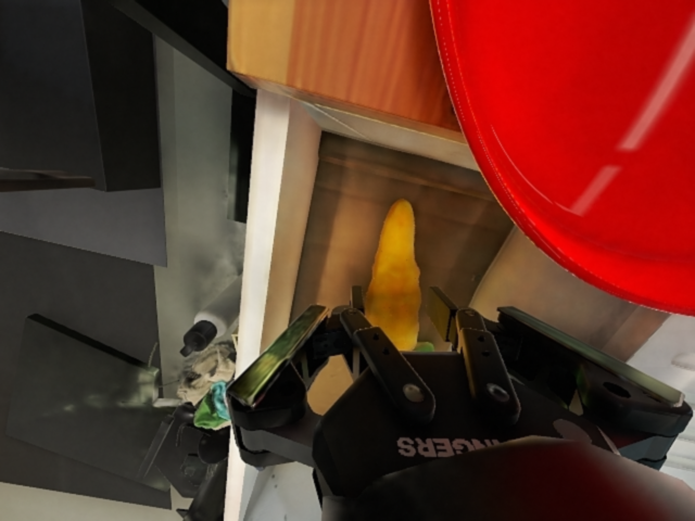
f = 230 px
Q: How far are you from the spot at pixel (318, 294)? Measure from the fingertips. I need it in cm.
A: 5.9 centimeters
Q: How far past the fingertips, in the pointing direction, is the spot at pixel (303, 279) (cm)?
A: 1.1 centimeters
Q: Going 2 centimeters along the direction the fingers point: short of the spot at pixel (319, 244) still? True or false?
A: false
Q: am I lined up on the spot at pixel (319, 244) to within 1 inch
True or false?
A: false
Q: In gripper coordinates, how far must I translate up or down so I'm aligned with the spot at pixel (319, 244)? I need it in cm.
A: 3.7 centimeters up
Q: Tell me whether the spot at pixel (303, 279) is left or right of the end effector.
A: left
